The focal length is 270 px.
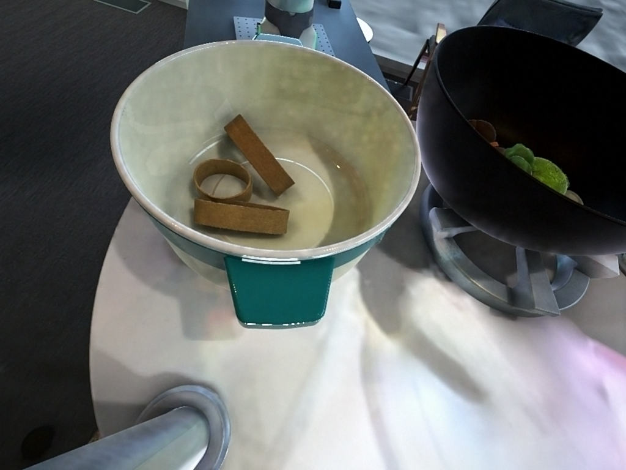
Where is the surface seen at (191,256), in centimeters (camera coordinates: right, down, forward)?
(-4.6, 0.8, 10.2)

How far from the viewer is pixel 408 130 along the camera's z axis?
126mm

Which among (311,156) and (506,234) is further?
(311,156)

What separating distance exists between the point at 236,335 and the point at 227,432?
0.143ft

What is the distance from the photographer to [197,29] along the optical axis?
83.2 centimetres

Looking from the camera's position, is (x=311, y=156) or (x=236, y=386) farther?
(x=311, y=156)

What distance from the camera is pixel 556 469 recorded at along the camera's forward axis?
14.5 centimetres

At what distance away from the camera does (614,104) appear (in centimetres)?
19.4

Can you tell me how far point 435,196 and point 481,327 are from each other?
0.098 metres

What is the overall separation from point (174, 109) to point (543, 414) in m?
0.264

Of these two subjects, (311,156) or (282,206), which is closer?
(282,206)

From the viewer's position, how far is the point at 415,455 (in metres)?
0.137

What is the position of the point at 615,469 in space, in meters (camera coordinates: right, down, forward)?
(0.166, 0.129, 0.149)

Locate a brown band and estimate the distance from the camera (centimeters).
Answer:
[246, 144], 15.1 centimeters

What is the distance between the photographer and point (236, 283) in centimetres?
8.2

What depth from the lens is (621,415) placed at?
16.4cm

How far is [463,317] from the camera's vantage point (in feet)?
0.585

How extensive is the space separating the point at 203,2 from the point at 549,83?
3.662 feet
